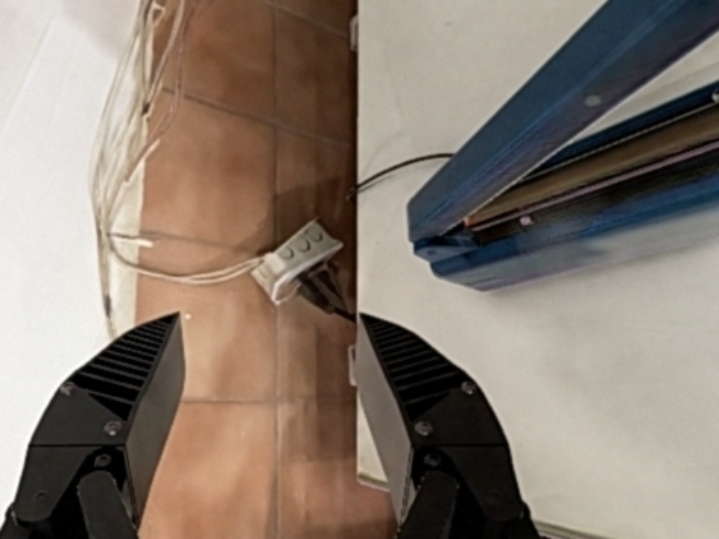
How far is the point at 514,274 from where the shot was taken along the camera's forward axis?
430 mm

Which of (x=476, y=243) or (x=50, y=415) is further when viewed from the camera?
(x=476, y=243)

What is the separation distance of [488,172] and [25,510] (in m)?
0.262

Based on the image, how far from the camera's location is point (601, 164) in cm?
33.7

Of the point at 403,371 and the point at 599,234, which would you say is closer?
the point at 403,371

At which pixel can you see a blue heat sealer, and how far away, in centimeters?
(680,163), 32.0 centimeters

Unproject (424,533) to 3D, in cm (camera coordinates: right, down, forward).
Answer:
(1.2, 4.9, 10.2)

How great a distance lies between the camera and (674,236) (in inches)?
14.11

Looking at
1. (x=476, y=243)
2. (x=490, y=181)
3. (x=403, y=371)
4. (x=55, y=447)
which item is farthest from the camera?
(x=476, y=243)

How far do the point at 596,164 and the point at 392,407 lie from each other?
253 millimetres

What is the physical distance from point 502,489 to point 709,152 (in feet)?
0.873

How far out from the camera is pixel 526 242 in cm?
38.2

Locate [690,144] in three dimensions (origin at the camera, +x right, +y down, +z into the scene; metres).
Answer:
(0.163, -0.062, 0.305)

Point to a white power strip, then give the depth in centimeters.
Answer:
[315,248], 70.8 centimeters

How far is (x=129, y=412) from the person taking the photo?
12.2 cm

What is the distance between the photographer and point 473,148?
30.5 centimetres

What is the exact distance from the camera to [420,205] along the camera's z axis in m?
0.370

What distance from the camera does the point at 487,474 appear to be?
118 mm

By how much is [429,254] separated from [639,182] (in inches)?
5.18
